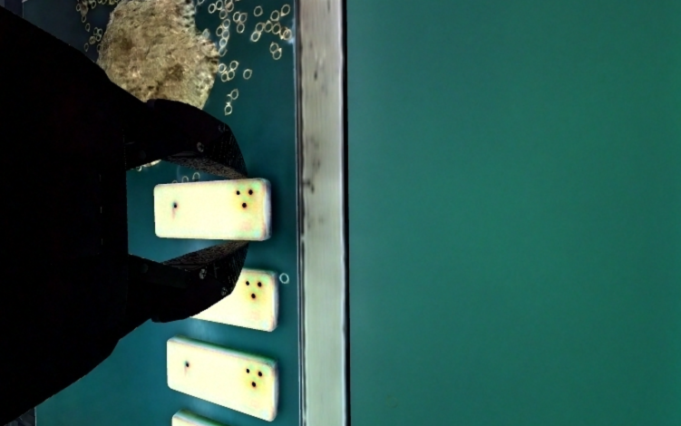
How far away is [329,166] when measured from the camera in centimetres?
17.5

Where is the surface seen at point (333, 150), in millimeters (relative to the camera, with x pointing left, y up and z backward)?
(7, 48, -173)

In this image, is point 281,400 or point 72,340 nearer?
point 72,340

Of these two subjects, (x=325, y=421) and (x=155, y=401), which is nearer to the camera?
(x=325, y=421)

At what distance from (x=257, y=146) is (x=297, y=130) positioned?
0.04 meters

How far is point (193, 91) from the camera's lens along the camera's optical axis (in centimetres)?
20.6

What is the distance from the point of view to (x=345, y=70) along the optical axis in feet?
0.57

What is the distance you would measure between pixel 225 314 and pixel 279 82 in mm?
203

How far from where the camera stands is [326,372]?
17.9 centimetres

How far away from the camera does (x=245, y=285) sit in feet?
0.63

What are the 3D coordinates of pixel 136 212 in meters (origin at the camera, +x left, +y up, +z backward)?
(0.220, 0.001, -0.241)

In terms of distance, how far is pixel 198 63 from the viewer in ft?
0.66

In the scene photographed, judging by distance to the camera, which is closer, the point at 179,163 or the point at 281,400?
the point at 179,163

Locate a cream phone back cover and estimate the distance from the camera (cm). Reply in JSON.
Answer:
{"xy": [237, 217], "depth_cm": 18.4}

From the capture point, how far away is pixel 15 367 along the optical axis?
0.143ft

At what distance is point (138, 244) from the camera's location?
0.24m

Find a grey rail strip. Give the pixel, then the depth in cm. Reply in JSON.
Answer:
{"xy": [316, 353], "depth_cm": 18.1}

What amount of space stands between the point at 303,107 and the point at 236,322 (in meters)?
0.19

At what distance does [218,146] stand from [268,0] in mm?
147
